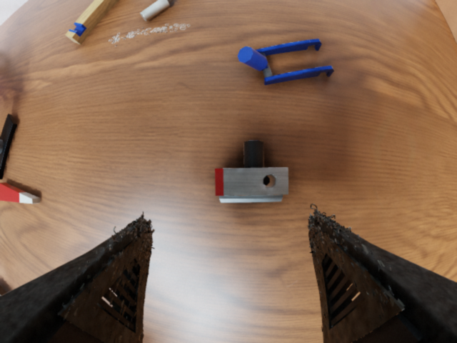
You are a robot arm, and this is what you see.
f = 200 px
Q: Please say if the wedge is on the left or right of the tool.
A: left
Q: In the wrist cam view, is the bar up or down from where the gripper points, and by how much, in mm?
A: up 154
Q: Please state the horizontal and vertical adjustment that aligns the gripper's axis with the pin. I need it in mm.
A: left 71 / up 143
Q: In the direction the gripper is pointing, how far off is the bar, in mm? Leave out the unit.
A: 170
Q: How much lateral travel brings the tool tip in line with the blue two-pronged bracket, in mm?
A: right 12
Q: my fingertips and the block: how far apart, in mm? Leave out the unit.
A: 48
